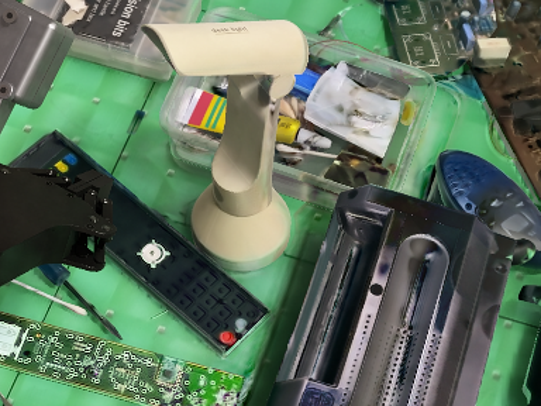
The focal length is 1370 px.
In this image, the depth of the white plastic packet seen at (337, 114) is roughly 0.961 metres.
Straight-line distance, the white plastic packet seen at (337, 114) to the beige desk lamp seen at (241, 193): 0.128 metres.
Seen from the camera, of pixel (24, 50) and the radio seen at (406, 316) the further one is the radio seen at (406, 316).
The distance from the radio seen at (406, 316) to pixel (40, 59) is 0.310 metres.
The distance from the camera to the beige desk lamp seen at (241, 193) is 0.865 metres.
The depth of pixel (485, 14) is 1.050 metres.
